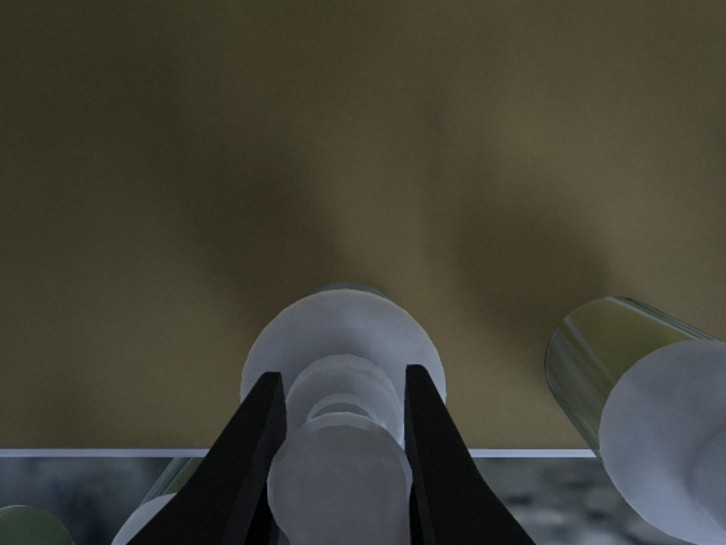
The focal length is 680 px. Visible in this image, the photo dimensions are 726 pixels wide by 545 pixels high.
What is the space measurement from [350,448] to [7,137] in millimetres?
211

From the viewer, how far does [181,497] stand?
3.44 inches

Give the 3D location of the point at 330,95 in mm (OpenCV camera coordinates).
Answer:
(-12, -65, 252)

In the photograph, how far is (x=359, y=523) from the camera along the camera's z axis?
11.0 centimetres

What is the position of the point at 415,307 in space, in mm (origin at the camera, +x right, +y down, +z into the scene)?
(20, 14, 265)

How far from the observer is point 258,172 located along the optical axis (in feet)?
0.844

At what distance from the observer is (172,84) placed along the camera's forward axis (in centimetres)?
25.3

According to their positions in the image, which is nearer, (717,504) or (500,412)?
(717,504)

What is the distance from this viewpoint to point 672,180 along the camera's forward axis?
256mm

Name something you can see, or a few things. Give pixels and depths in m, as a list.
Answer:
- pump bottle (669, 380): 0.175 m

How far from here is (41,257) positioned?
0.264m

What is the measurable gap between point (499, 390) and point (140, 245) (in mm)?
150

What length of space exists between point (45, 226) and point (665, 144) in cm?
23.5

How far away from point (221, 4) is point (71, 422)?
171 mm

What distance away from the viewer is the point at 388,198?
0.847 feet

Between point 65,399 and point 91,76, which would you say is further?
point 65,399

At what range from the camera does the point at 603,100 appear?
0.825ft
